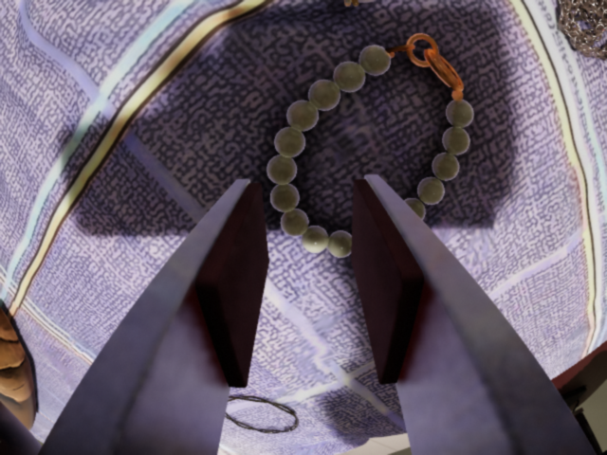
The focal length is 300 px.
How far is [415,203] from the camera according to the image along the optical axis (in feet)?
0.310

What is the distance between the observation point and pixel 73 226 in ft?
0.346

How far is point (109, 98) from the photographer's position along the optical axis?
8.3 cm

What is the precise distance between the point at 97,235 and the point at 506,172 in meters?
0.172

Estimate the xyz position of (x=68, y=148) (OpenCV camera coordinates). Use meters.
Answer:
(-0.098, -0.033, 0.094)

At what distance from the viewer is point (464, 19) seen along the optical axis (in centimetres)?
7.3

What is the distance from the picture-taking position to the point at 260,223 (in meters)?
0.069

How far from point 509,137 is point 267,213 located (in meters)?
0.095

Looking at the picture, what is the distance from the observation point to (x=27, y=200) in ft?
0.330

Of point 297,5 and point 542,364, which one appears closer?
point 297,5

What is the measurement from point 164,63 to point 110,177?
50 mm

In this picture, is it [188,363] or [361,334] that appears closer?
[188,363]

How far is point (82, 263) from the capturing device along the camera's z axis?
0.114m

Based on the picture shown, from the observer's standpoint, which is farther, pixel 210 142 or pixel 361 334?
pixel 361 334

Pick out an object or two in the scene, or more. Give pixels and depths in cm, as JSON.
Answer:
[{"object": "thin bangle", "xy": [245, 397], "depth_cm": 15.5}, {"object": "beaded bracelet", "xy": [463, 117], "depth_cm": 7.9}]

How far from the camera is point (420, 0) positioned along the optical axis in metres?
0.072

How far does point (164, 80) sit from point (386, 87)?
0.234 ft

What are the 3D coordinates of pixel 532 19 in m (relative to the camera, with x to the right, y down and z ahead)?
(0.086, -0.078, 0.068)
